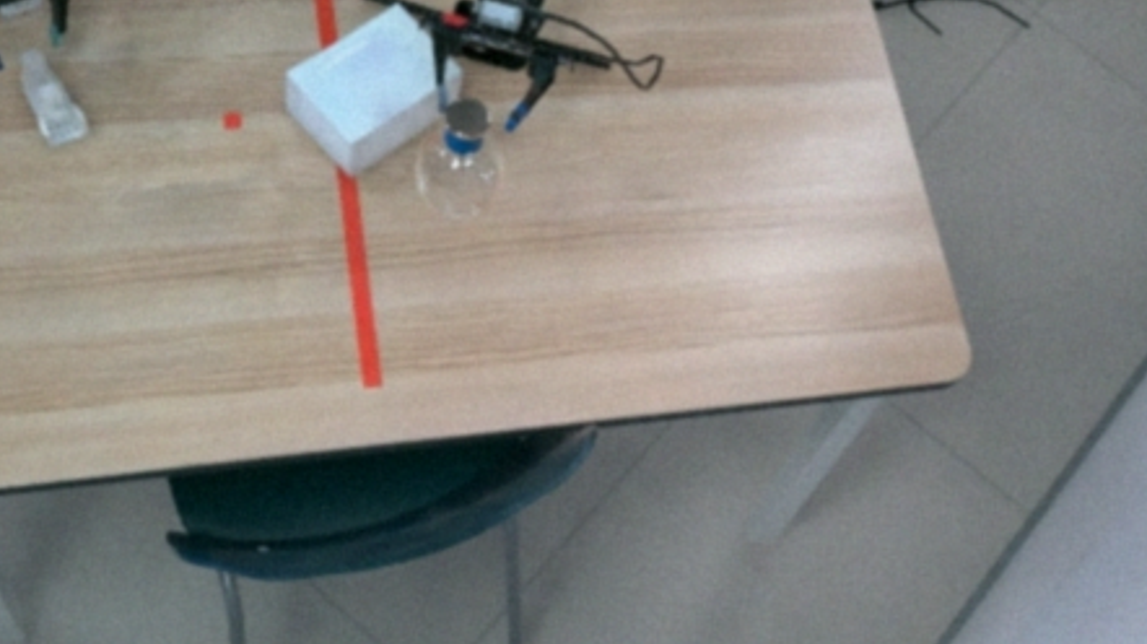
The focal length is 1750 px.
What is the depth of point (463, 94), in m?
1.993
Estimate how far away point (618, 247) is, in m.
1.945
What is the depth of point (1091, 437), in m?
2.705
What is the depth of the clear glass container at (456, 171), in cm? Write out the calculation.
True size: about 9.3 cm
Edge pixels: (415, 171), (503, 171)
Size in the image = 503 - 415 = 88 px
Depth = focal length * true size / size in the image = 1750 * 9.3 / 88 = 184.9 cm
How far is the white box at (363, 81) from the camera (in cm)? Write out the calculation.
True size: about 13.1 cm
Edge pixels: (337, 41), (404, 142)
Size in the image = sqrt((404 - 337)^2 + (142 - 41)^2) = 121 px
Depth = focal length * true size / size in the image = 1750 * 13.1 / 121 = 189.5 cm
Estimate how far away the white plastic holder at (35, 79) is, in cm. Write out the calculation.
True size: about 10.1 cm
Edge pixels: (26, 52), (70, 139)
Size in the image = sqrt((70 - 26)^2 + (139 - 52)^2) = 97 px
Depth = focal length * true size / size in the image = 1750 * 10.1 / 97 = 182.2 cm
